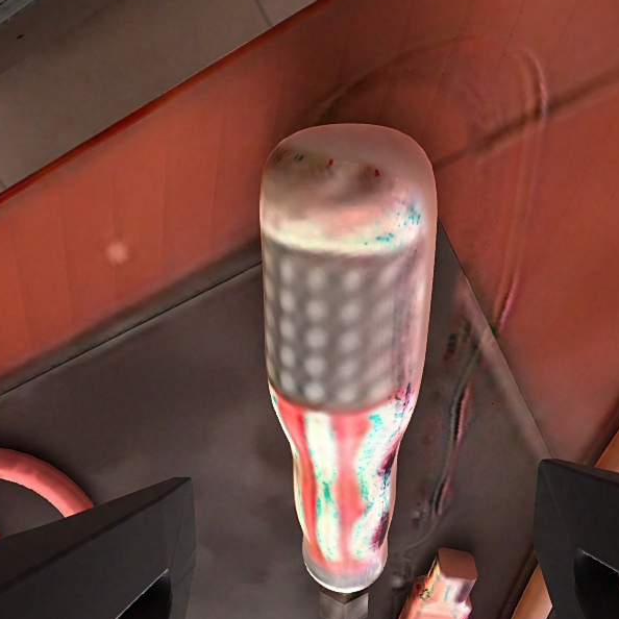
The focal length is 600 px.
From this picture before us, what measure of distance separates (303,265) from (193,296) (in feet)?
0.164

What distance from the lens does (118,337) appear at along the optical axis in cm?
15.3

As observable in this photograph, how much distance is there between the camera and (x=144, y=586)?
6.9cm

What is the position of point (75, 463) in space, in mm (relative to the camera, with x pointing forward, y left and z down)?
(172, 65, 43)

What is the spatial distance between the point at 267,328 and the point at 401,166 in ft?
0.140

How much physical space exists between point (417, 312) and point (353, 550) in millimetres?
69

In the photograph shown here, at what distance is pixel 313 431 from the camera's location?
0.125 meters

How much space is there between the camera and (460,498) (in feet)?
0.565

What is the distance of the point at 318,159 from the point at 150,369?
81mm

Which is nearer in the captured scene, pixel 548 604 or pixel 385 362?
pixel 385 362

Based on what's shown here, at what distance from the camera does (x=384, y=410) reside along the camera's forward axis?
4.78 inches

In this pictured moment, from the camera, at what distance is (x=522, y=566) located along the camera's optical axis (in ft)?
0.602

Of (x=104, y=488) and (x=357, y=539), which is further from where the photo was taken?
(x=104, y=488)

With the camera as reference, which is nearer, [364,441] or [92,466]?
[364,441]

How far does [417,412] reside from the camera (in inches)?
6.28

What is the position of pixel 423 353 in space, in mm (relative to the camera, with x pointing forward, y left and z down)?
(125, -24, 9)

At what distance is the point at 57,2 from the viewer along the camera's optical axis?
0.597 m
